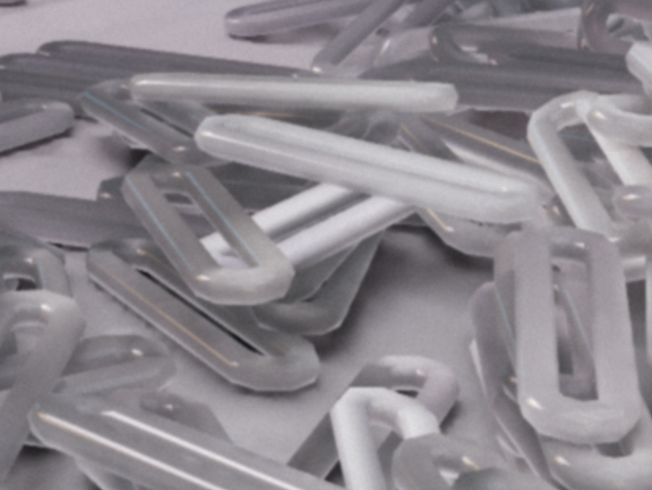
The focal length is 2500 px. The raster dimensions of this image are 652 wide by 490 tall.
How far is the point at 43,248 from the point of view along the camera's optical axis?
36.4 centimetres

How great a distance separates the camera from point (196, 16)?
551 millimetres

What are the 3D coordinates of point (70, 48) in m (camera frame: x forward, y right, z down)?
(0.502, -0.051, -0.040)

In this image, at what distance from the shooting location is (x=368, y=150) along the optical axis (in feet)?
1.25

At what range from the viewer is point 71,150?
1.458ft

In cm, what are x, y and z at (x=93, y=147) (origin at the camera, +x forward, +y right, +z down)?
(44.7, -4.2, -1.7)

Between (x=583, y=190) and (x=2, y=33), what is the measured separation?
19.5 centimetres

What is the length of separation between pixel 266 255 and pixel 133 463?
0.07 metres

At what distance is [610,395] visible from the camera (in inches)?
10.97

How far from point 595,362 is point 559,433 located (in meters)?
0.02

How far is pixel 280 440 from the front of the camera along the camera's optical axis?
0.32m

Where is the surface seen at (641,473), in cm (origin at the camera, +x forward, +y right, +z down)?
(27.1, 3.4, 2.5)

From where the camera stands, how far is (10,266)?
36.1 centimetres

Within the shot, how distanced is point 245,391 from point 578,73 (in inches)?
5.52

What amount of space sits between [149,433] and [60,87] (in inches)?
8.23

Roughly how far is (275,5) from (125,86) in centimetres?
10.0

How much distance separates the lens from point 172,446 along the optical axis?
0.887ft

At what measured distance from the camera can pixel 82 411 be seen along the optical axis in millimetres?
277
